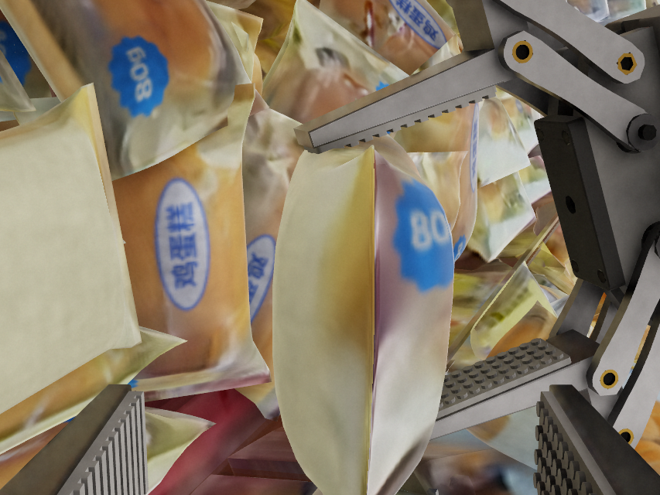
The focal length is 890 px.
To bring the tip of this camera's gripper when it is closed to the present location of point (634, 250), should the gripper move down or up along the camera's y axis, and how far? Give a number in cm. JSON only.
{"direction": "up", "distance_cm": 3.7}

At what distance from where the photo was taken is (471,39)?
25.8 centimetres

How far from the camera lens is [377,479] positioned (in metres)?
0.209

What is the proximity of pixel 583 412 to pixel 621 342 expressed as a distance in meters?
0.104

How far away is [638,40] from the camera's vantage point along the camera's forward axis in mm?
253

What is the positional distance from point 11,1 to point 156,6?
5.3 centimetres

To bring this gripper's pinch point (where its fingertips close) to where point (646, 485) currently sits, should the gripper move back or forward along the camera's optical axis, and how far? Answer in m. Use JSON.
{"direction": "back", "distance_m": 0.059}

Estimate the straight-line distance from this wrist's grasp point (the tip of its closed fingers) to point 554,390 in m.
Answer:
0.047

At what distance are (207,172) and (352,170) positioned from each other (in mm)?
187

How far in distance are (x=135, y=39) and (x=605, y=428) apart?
0.795ft

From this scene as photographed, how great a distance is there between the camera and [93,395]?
336mm

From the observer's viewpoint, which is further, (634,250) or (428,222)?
(634,250)

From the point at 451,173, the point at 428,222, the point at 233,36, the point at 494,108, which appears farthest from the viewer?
the point at 494,108

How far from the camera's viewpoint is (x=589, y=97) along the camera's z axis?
0.248m

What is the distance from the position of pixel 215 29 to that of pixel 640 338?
212 millimetres

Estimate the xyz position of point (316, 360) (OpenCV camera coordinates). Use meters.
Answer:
(-0.003, 0.026, 0.209)

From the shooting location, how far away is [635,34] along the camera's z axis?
0.252m

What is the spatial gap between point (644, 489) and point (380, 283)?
0.075 m

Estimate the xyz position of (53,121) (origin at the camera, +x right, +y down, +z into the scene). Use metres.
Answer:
(-0.090, -0.041, 0.294)

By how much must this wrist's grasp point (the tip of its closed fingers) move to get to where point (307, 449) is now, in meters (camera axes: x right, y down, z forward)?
(-0.008, 0.012, 0.023)

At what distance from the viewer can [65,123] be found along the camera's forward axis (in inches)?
11.58

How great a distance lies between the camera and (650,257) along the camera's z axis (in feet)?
0.854

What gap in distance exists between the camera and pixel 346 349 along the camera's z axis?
0.662ft

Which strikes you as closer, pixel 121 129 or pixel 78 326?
pixel 78 326

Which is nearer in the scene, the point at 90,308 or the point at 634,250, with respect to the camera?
the point at 634,250

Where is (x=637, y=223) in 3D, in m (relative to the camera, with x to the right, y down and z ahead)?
(0.091, -0.007, 0.263)

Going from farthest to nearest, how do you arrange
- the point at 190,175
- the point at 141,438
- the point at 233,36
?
the point at 233,36
the point at 190,175
the point at 141,438
